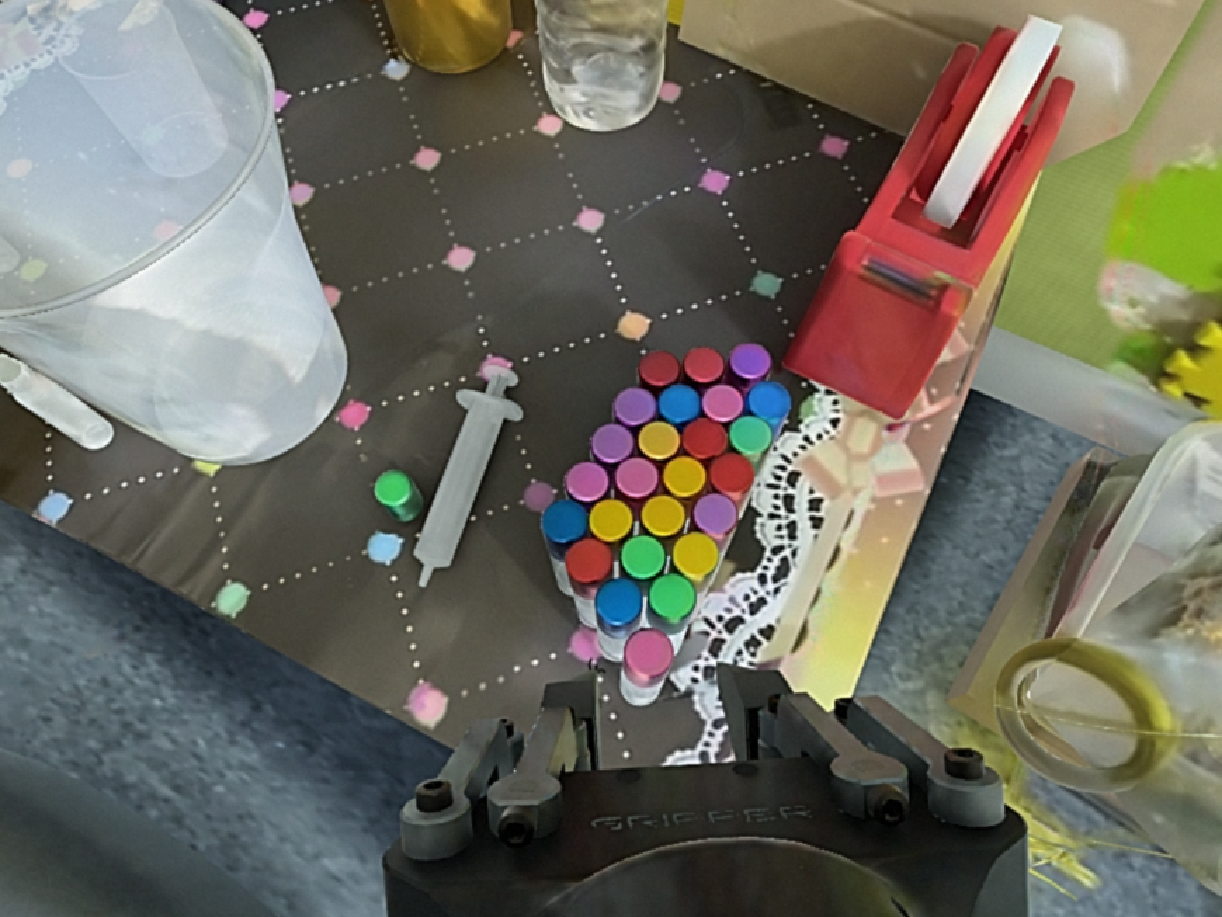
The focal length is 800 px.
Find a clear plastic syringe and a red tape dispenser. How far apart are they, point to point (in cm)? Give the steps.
Clear plastic syringe: at (455, 513), depth ~ 34.7 cm
Red tape dispenser: at (867, 323), depth ~ 33.5 cm
Difference in the image plane ~ 19.2 cm
Depth difference = 34.7 - 33.5 = 1.2 cm
Straight-line distance = sqrt(difference in the image plane**2 + depth difference**2) = sqrt(19.2**2 + 1.2**2) = 19.2 cm
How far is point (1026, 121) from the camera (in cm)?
40.4
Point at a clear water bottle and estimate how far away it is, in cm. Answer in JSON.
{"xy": [624, 0], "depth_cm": 37.0}
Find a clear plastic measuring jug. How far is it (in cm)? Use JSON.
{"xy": [152, 205], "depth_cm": 35.0}
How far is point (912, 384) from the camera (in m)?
0.347
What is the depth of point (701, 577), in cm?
27.1
